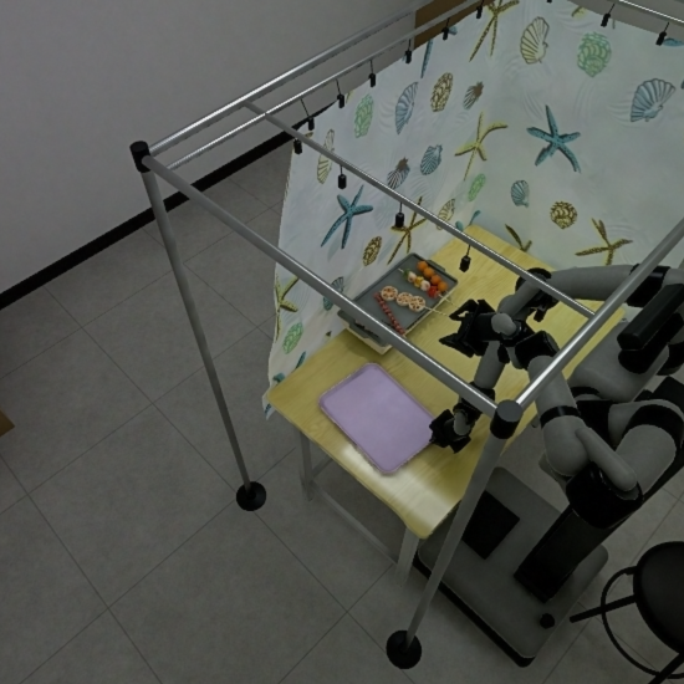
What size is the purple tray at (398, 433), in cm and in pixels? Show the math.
Actual size ≈ 31.0 cm
Edge pixels: (345, 378), (416, 453)
Apparent size = √((416 − 345)² + (453 − 378)²) = 103 px
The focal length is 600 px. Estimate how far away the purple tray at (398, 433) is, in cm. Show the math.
Distance = focal length × actual size ÷ apparent size = 600 × 31.0 ÷ 103 = 180.6 cm
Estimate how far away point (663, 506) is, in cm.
227.7
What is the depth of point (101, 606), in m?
2.124
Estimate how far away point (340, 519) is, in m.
2.285
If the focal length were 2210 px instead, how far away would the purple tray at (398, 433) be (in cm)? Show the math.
Distance = focal length × actual size ÷ apparent size = 2210 × 31.0 ÷ 103 = 665.1 cm
